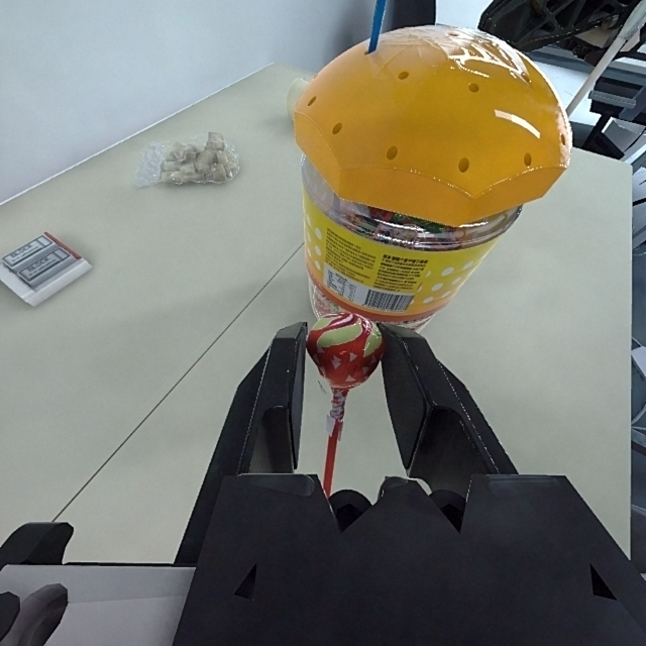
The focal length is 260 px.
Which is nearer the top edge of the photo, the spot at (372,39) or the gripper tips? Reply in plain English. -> The spot at (372,39) is nearer the top of the photo than the gripper tips.
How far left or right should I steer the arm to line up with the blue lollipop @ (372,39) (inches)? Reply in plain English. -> To line the gripper up with the blue lollipop @ (372,39), it needs to move 0.6 inches to the right.
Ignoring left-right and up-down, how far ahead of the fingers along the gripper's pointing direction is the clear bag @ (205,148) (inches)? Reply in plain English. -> The fingertips would draw even with the clear bag after a forward move of 15.2 inches.
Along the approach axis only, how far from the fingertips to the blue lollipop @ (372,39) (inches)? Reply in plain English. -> Counting only the direction the gripper points, the blue lollipop @ (372,39) is ahead of the jaw tips by 3.2 inches.
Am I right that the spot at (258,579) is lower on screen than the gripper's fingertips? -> Yes.
